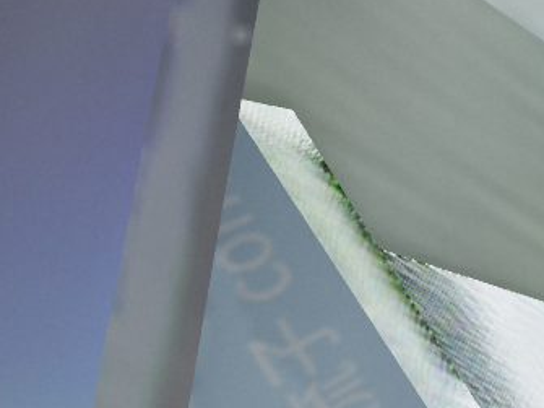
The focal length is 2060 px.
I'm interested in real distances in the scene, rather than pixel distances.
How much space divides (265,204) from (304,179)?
0.03m

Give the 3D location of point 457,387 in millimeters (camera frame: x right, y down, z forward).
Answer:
(25, 25, 281)

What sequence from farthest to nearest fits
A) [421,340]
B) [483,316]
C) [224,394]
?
[483,316]
[421,340]
[224,394]

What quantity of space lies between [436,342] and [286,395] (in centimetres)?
5.1

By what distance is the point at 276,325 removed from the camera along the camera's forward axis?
0.24 m

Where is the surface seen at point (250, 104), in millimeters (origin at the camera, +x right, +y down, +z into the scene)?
(-3, -13, 274)

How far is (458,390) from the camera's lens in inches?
11.07

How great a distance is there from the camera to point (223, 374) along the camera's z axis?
0.23 m

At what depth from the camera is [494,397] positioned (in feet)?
0.98

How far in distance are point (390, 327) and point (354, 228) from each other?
0.01 meters

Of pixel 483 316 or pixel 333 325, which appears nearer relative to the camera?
pixel 333 325

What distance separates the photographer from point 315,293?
0.24m

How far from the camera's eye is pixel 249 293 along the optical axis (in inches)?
9.35

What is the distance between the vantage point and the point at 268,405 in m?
0.23

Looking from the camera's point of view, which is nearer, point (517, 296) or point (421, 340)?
point (421, 340)

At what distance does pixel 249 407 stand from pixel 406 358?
49 mm

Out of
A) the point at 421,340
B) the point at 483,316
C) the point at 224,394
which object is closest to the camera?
the point at 224,394

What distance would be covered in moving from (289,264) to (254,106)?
37 millimetres

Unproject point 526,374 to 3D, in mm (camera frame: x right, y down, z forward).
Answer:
(38, 25, 305)

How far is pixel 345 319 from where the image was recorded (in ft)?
0.81

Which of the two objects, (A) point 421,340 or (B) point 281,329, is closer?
(B) point 281,329

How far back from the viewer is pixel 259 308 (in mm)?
238
